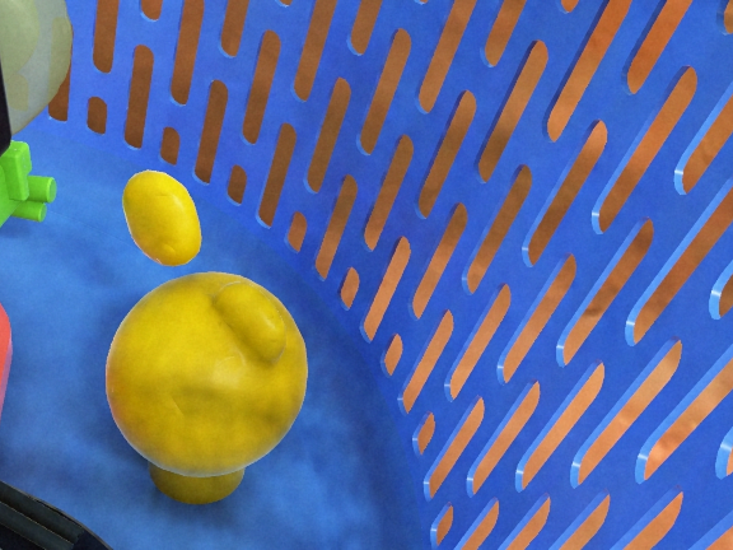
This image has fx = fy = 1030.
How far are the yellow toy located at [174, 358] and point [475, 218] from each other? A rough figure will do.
Straight line: 9 cm.
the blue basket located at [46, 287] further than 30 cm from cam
Yes
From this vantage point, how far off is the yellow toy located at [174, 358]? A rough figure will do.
Depth: 27 cm.
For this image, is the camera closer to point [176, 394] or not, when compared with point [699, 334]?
No
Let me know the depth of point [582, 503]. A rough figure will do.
Estimated at 21 cm.
